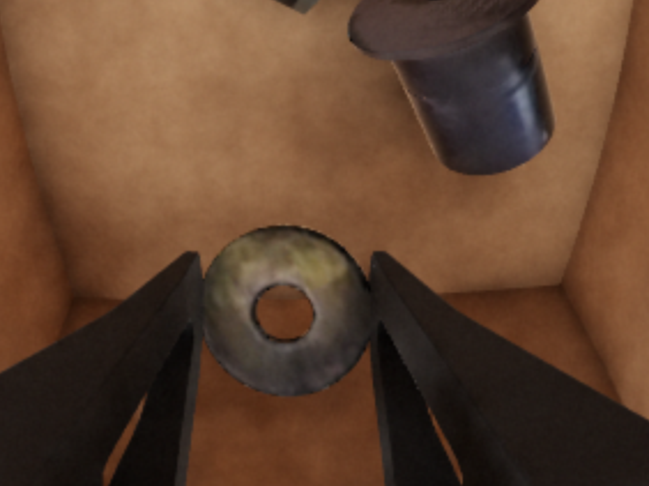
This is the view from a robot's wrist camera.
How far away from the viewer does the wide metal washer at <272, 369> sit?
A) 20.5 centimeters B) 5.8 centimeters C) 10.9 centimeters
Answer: C
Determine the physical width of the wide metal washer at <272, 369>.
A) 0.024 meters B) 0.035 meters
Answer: B
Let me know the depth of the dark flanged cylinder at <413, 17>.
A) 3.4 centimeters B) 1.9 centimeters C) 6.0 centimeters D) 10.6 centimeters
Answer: D
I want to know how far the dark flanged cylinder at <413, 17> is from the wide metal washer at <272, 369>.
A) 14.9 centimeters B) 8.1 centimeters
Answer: B
